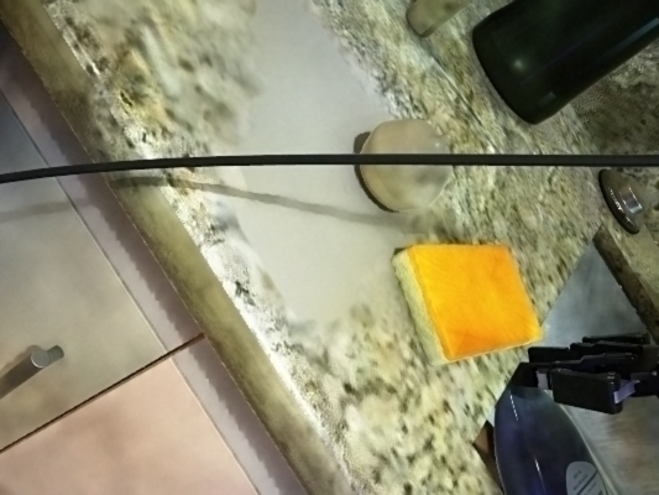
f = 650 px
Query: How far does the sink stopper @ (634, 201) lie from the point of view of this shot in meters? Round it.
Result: 0.71 m
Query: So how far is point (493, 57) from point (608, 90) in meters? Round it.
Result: 0.21 m
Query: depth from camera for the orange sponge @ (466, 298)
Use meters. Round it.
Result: 0.39 m
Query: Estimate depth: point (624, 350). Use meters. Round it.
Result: 0.57 m
